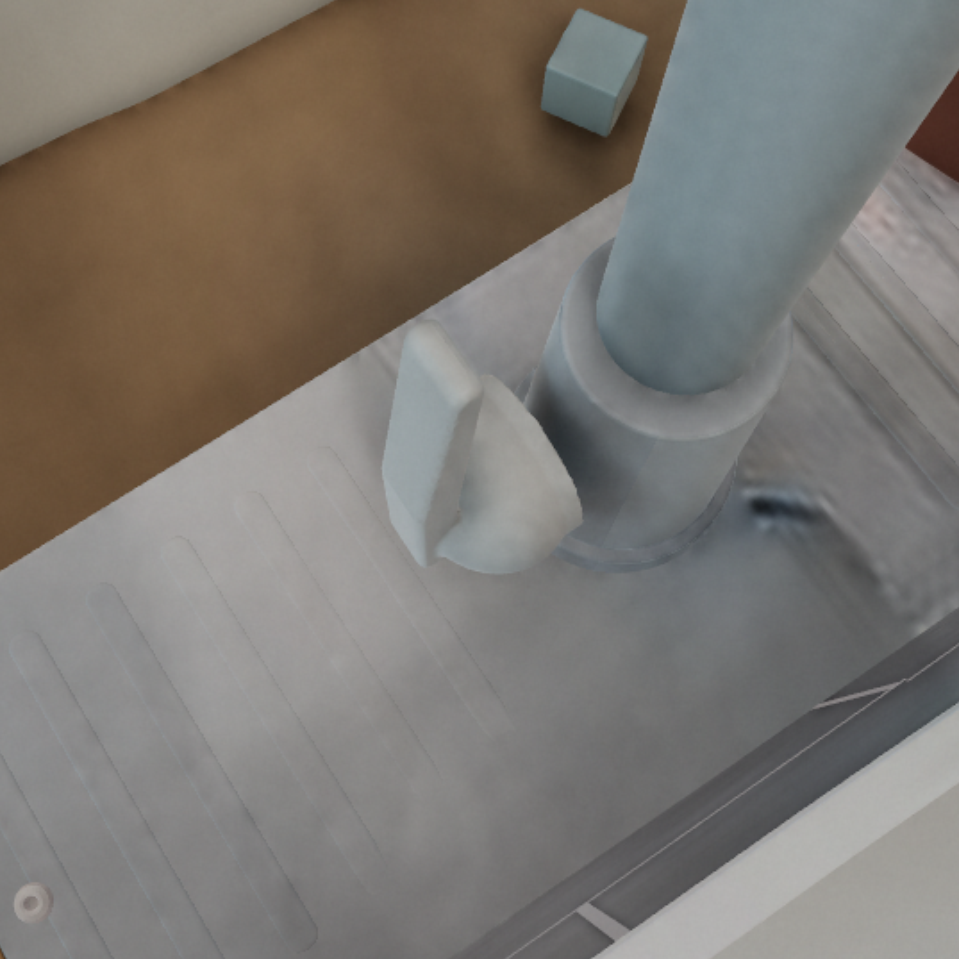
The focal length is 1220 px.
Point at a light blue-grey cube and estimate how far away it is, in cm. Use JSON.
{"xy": [592, 50], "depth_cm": 37.3}
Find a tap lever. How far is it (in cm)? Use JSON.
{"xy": [466, 433], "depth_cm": 15.1}
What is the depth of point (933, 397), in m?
0.262
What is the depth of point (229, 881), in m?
0.240
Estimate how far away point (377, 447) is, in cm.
26.3
